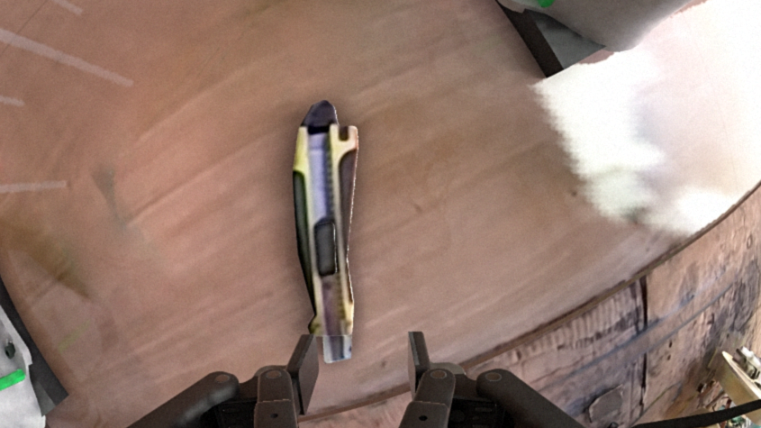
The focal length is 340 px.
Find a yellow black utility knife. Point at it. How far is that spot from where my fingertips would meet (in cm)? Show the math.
Where the fingertips would meet: pixel (362, 350), depth ≈ 15.9 cm
Yellow black utility knife: pixel (333, 195), depth ≈ 18.7 cm
Ahead = object depth − fingertip depth = 18.7 − 15.9 = 2.8 cm
Right of the fingertips ≈ -1.7 cm
Down from the fingertips ≈ -7.7 cm
Total distance = √(ahead² + right² + down²) = √(2.8² + (-1.7)² + (-7.7)²) = 8.4 cm
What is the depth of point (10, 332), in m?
0.17
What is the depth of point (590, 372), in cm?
22.4
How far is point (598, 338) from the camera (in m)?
0.22
